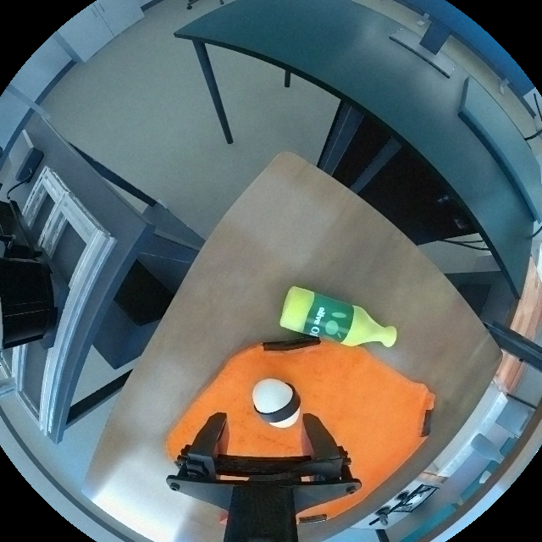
1. In the tool frame, what is the left/right and up/down move toward the yellow green bottle at pixel (347, 322)? (Unit: cm) Leave out the unit. Count right and down as positive.
(+6.2, -7.5)
2. Work out how much the end effector should move sideways and vertically to point at the white toy food at pixel (284, 413). (Unit: cm) Leave out the unit. Positive means right and down.
(+1.4, +0.0)
3. How far do the fingertips need to slide left or right to match up with the point at (261, 235)? (Unit: cm) Leave out the unit. Positive means right.
-0.5
